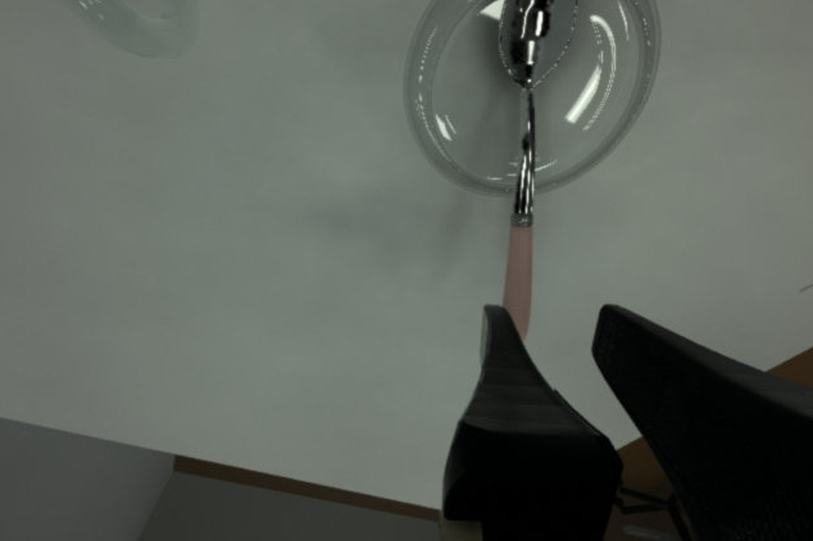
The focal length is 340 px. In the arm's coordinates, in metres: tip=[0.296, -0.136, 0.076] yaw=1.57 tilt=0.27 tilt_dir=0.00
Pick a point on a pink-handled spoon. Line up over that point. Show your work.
Pink-handled spoon: pixel (525, 48)
Where the gripper would land: (527, 274)
Offset right in the image ≈ -0.007 m
Offset up in the image ≈ 0.081 m
Image right, in the arm's axes = (cos(yaw), sin(yaw)) = (cos(1.57), sin(1.57)) = (0.001, 1.000)
Image up, in the arm's axes = (-sin(yaw), cos(yaw)) = (-1.000, 0.001)
Move = offset right * image right + offset up * image up = -0.007 * (0.001, 1.000) + 0.081 * (-1.000, 0.001) = (-0.081, -0.007) m
New position = tip + move = (0.296, -0.136) + (-0.081, -0.007) = (0.215, -0.143) m
Distance to move = sqrt((-0.081)^2 + (-0.007)^2) = 0.081 m
Lined up to begin with (within 0.02 m)? 0.081 >= 0.02, so no
